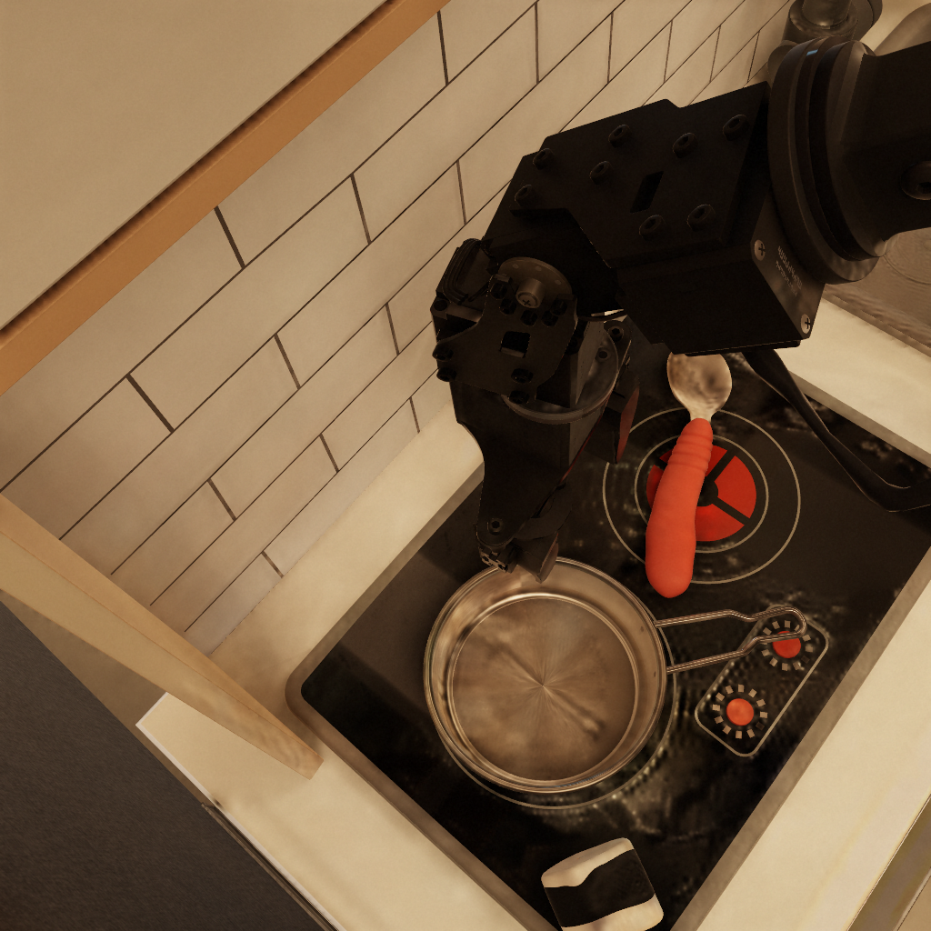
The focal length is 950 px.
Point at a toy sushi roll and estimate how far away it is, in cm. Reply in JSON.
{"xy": [582, 888], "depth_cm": 34.9}
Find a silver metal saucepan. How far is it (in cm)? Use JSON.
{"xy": [582, 717], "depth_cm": 40.8}
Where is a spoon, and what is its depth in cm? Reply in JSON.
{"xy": [685, 469], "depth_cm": 44.0}
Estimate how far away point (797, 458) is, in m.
0.455
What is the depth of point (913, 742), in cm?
39.9
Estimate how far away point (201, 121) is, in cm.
16.9
